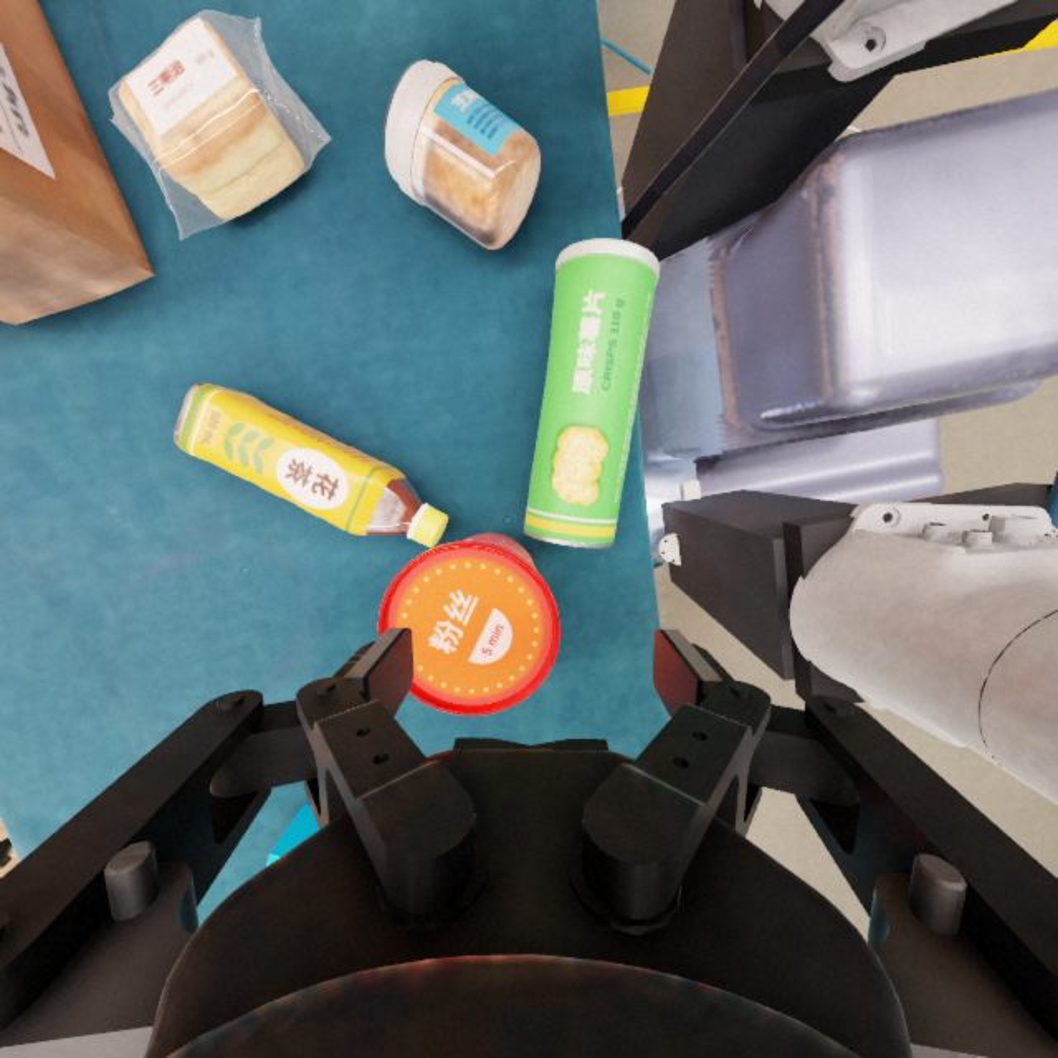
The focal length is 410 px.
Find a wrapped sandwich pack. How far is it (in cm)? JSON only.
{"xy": [232, 123], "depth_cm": 27.0}
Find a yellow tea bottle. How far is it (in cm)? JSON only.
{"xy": [240, 447], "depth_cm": 30.5}
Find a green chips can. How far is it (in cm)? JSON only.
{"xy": [592, 301], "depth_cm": 27.0}
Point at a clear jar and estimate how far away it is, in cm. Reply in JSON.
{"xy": [498, 159], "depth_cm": 25.8}
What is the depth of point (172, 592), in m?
0.385
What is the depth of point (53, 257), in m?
0.287
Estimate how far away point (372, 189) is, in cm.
32.6
